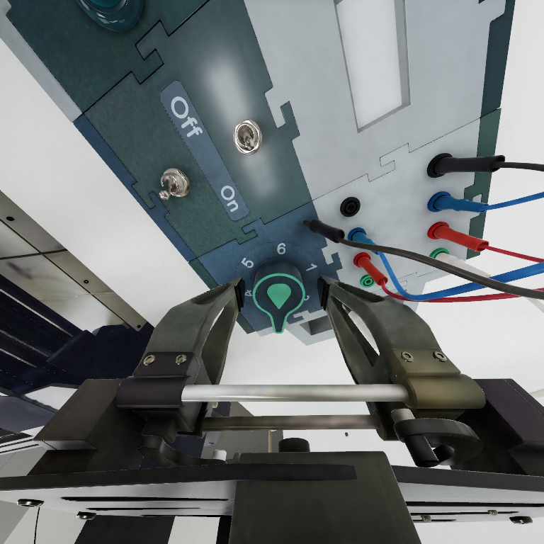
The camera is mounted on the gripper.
Is the surface at [355, 234] less than 6in from the gripper's fingertips? Reply YES or NO. YES
Is the surface at [220, 176] less than 2in from the gripper's fingertips? Reply YES or NO. NO
Is the surface at [380, 45] less than 8in from the gripper's fingertips? Reply YES or NO. YES
